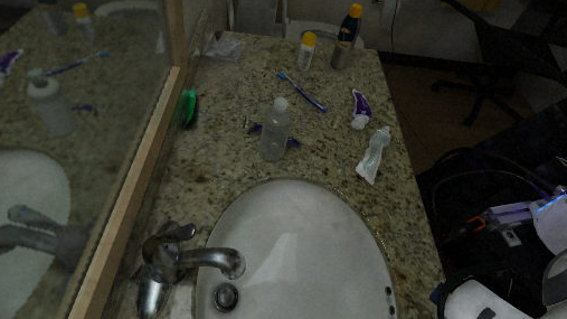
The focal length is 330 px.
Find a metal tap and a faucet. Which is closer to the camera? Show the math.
Metal tap: at (161, 283), depth ≈ 51.8 cm
Faucet: at (157, 251), depth ≈ 46.8 cm
Compare the depths: 46.8 < 51.8
Closer to the camera: faucet
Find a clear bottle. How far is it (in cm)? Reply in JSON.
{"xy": [280, 134], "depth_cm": 65.4}
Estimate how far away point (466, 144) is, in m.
1.96
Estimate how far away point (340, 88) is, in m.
0.92
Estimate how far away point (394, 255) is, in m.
0.60
